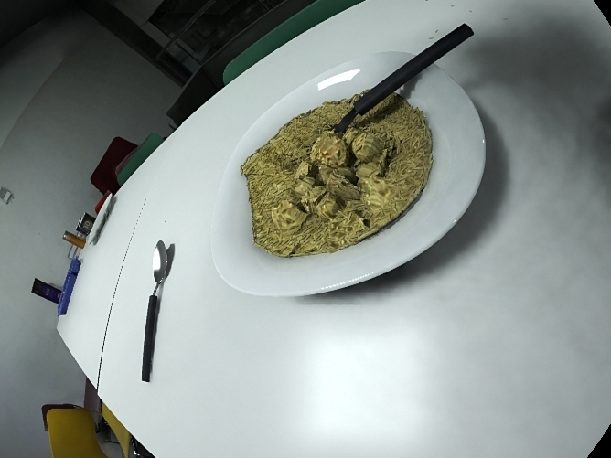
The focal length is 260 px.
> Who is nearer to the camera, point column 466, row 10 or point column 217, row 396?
point column 217, row 396
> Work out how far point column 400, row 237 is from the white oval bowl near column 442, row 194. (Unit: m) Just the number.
0.030
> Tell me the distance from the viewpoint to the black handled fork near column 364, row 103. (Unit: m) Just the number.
0.175
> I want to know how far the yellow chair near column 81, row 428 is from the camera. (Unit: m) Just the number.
0.619
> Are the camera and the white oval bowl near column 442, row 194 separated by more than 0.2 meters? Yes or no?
No.
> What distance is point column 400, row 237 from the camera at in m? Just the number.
0.114
